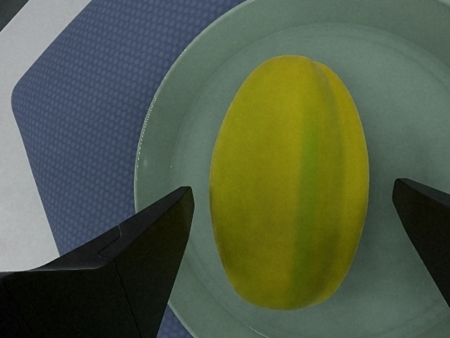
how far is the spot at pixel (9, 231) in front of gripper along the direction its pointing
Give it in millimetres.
155 mm
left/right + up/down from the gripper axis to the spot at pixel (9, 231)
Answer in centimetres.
Left: 29.9 cm; down: 14.6 cm
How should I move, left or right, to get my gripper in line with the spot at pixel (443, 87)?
Right
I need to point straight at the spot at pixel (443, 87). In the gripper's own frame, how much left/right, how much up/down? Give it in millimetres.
Right: 71 mm; up: 37 mm
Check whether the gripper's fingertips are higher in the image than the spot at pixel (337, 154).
No
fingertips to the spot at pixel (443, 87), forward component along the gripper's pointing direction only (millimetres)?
32 mm
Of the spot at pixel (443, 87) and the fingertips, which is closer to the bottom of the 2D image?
The fingertips
